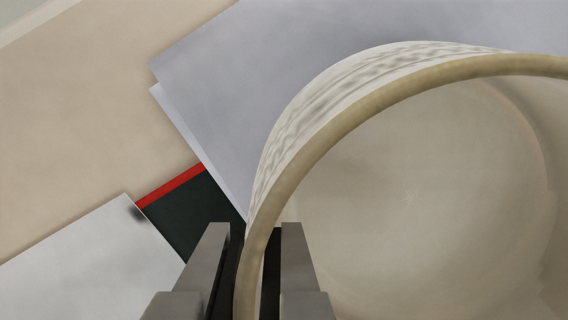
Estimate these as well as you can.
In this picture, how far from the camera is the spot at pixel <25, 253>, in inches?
around 8.8 inches

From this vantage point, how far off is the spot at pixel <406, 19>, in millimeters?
around 211 millimeters

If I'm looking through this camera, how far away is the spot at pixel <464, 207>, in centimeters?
around 18.7 centimeters

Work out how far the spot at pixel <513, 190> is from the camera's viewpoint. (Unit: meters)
around 0.186 meters

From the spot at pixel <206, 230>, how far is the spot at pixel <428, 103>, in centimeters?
around 7.7 centimeters

